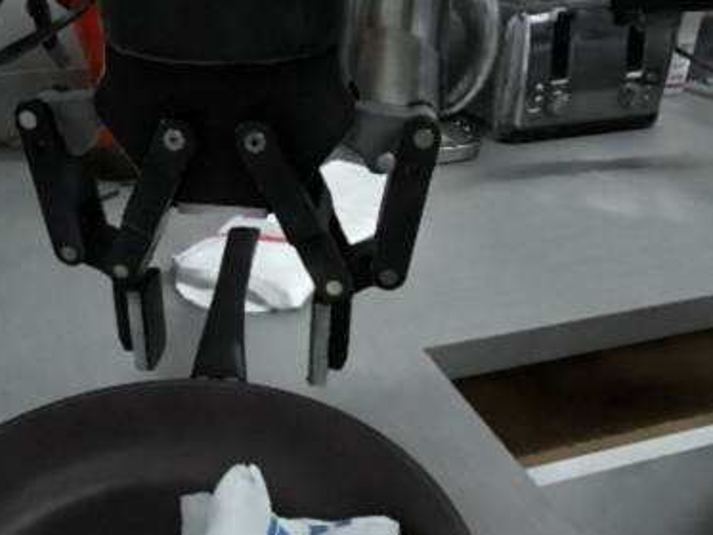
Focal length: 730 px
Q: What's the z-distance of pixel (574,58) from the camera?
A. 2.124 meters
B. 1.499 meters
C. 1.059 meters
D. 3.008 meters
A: C
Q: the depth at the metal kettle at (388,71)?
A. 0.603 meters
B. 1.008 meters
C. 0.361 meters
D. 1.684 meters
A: B
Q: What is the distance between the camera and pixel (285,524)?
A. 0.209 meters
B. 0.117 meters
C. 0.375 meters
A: C
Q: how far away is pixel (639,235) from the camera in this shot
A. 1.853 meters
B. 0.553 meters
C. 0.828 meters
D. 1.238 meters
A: C
